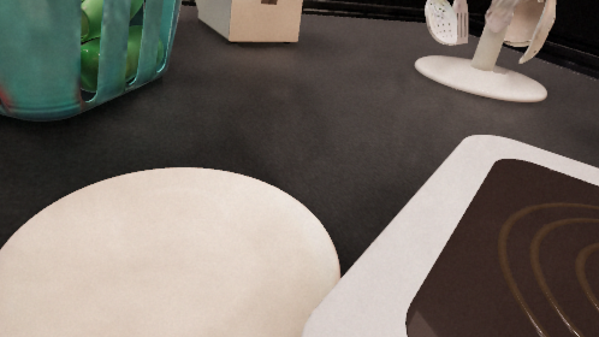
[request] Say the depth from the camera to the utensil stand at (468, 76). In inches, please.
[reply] Close to 13.9 in.
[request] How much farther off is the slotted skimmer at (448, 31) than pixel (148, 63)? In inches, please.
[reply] My estimate is 5.3 in.
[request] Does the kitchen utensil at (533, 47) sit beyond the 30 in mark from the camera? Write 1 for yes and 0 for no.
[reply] 0
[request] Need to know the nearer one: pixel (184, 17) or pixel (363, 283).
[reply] Pixel (363, 283), it seems.
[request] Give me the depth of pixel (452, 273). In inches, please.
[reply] Approximately 3.5 in.
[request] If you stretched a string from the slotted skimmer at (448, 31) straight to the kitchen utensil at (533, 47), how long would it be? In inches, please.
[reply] I get 2.9 in.
